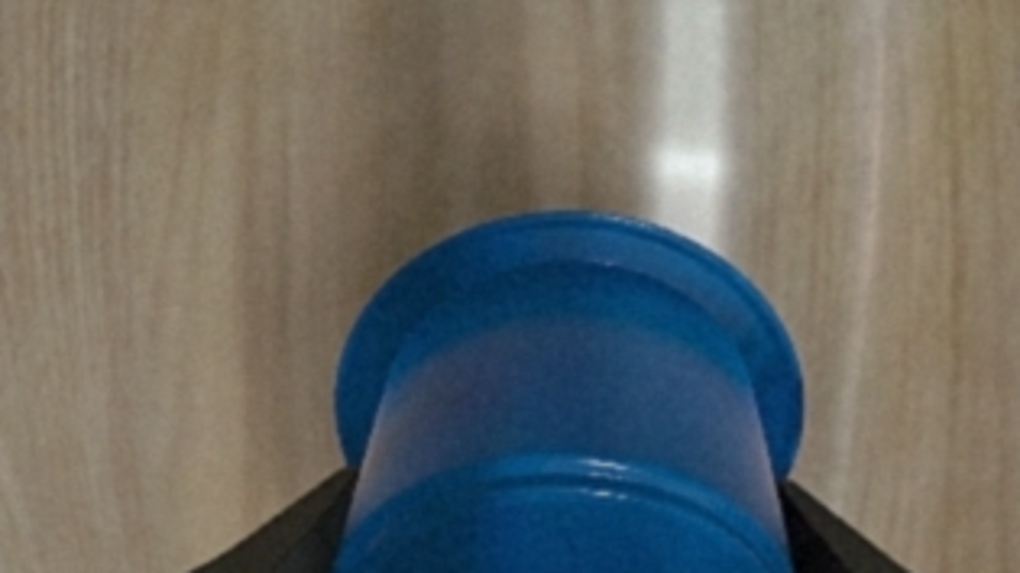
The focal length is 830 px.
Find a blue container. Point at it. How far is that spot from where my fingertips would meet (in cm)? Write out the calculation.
Where the fingertips would meet: at (566, 508), depth ≈ 12.0 cm
Blue container: at (552, 448), depth ≈ 8.5 cm
Forward = object depth - fingertip depth = 8.5 - 12.0 = -3.5 cm
Right of the fingertips ≈ -0.2 cm
Down from the fingertips ≈ -1.3 cm
Total distance = √(forward² + right² + down²) = √((-3.5)² + (-0.2)² + (-1.3)²) = 3.7 cm
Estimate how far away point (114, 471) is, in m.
0.228
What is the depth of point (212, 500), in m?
0.230
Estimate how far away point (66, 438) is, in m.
0.226
